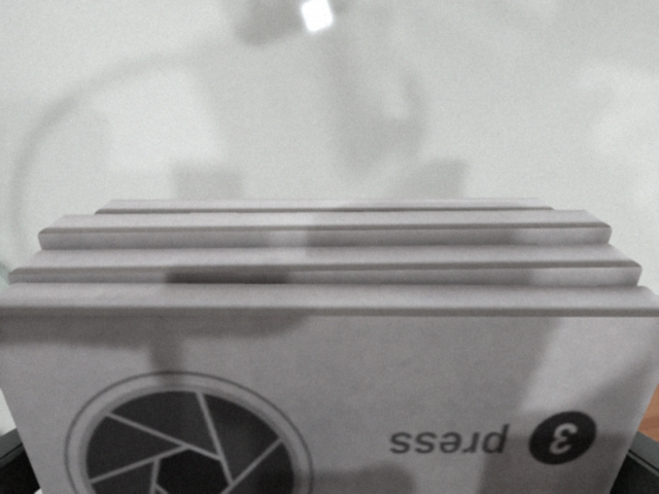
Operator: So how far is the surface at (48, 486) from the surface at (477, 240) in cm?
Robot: around 7.5 cm
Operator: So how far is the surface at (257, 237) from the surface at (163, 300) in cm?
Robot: around 1.7 cm
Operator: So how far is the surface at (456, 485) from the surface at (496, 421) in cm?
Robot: around 1.4 cm
